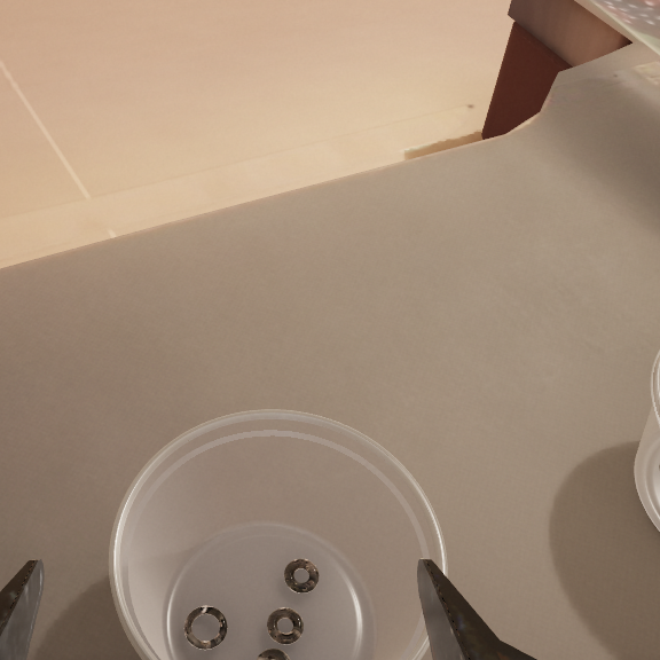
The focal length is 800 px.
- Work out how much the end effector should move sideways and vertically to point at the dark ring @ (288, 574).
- right by 21 mm, down by 120 mm
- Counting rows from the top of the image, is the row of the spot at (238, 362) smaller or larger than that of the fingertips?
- smaller
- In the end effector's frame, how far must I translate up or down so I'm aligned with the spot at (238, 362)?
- down by 76 mm
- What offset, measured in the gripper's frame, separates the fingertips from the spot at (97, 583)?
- left by 59 mm, down by 125 mm, forward by 132 mm
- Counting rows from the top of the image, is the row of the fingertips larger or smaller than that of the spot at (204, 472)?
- larger
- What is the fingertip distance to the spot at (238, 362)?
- 255 mm
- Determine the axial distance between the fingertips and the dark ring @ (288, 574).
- 132 mm
